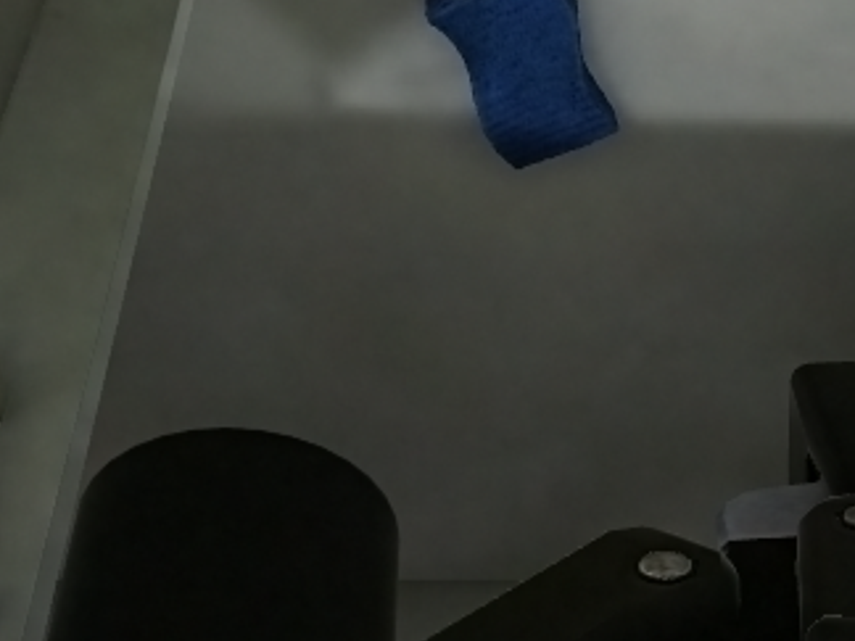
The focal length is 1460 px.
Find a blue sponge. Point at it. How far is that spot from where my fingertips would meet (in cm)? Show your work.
Where the fingertips would meet: pixel (839, 439), depth: about 17.1 cm
Blue sponge: pixel (523, 25), depth: about 77.1 cm
Forward = object depth - fingertip depth = 77.1 - 17.1 = 60.0 cm
Right of the fingertips: about -5.6 cm
Down from the fingertips: about -18.2 cm
Straight-line distance = sqrt(forward^2 + right^2 + down^2) = sqrt(60.0^2 + (-5.6)^2 + (-18.2)^2) = 62.9 cm
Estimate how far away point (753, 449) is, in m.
1.068
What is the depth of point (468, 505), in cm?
109.7
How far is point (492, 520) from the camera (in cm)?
111.2
